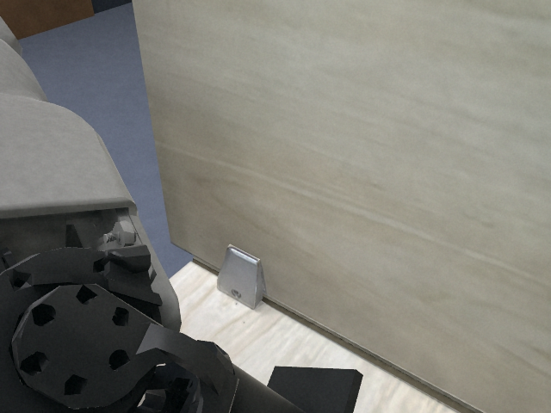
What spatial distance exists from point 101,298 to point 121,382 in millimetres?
27

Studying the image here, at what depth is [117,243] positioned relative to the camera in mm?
181

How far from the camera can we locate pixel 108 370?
0.131 metres

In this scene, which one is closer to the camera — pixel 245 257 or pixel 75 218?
pixel 75 218

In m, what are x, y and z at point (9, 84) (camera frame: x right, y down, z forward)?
(-0.165, -0.076, 0.258)

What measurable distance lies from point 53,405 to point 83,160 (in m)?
0.114

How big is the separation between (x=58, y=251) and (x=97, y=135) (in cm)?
10.2

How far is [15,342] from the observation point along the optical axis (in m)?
0.121

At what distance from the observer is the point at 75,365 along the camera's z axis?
12.6cm

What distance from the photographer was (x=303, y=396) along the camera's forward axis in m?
0.218

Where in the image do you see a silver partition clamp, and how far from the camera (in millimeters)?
(244,271), 394 millimeters

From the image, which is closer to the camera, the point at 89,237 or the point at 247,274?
the point at 89,237

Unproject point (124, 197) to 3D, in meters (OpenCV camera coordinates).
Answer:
(-0.071, -0.004, 0.195)

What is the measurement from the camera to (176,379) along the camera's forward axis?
188mm

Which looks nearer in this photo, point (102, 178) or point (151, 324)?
point (151, 324)

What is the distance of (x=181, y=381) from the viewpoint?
189 mm

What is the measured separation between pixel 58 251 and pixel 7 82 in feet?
0.580

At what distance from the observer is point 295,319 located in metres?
0.405
